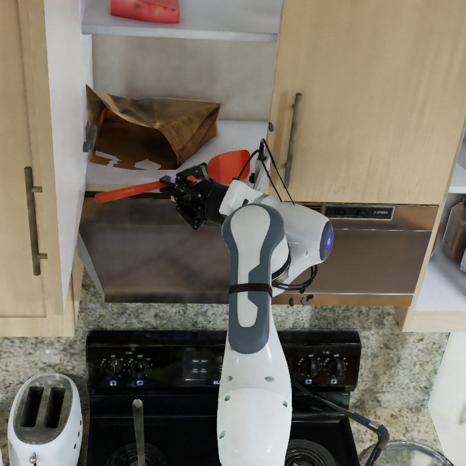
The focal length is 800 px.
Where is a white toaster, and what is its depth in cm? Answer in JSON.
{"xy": [59, 425], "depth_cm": 208.2}
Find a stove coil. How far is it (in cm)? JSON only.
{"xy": [326, 463], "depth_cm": 219.7}
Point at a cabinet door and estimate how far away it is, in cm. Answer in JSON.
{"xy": [54, 138], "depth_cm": 112.7}
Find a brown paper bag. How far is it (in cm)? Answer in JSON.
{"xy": [136, 131], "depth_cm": 177.5}
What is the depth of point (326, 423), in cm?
233.0
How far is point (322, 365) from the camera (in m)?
2.216
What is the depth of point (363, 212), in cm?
165.3
